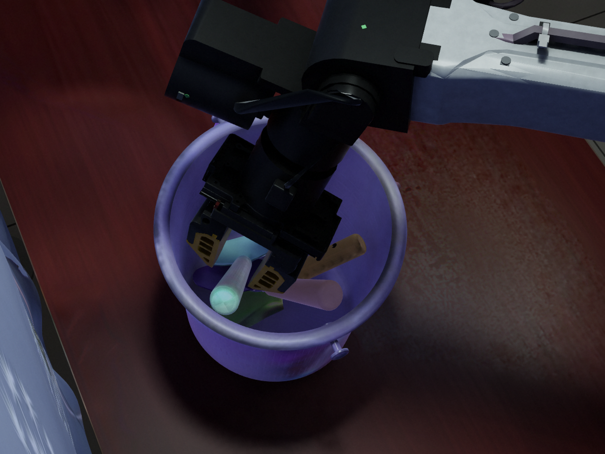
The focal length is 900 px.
Input: what depth is the spot at pixel (208, 328) at
(a) 316 centimetres (b) 74 centimetres (c) 653 centimetres (d) 153 centimetres
Output: (b)
Input: Estimate the distance from the camera to the spot at pixel (501, 78).
(a) 85 centimetres (b) 48 centimetres (c) 16 centimetres (d) 28 centimetres
Output: (b)
Input: What depth would a depth sensor at the camera report for the spot at pixel (391, 259)?
(a) 142 centimetres (b) 71 centimetres
Output: (b)
Input: Can you tell how far the spot at pixel (182, 180) is from the camera?
(a) 73 centimetres (b) 166 centimetres (c) 110 centimetres
Output: (a)
Input: State how much farther from the camera the spot at pixel (276, 128) is than the spot at pixel (397, 44).
(a) 20 centimetres (b) 9 centimetres (c) 43 centimetres
Output: (b)
Input: From the camera, how far is the spot at pixel (580, 135)?
(a) 160 centimetres (b) 90 centimetres (c) 51 centimetres
Output: (c)
Input: What's the spatial distance between the spot at pixel (182, 180) and the spot at pixel (580, 135)?
(a) 15 centimetres (b) 33 centimetres
Output: (b)
